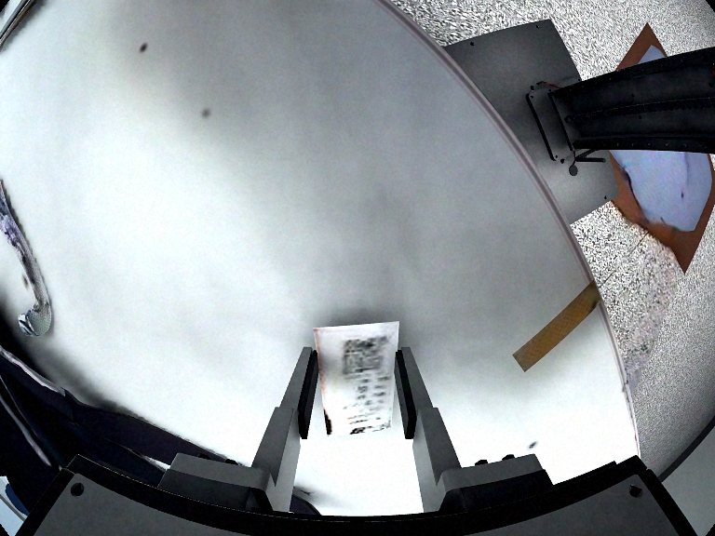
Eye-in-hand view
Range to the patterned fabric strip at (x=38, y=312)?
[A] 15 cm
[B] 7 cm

[A]

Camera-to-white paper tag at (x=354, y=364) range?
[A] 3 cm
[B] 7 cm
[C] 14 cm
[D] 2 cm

[C]

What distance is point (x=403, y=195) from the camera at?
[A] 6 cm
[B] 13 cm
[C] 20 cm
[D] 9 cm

[B]

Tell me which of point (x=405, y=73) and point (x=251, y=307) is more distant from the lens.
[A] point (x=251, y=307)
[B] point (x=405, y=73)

[A]

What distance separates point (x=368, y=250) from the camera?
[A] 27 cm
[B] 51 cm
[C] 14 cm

[C]

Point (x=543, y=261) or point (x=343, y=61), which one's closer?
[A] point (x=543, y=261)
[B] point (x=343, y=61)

[B]

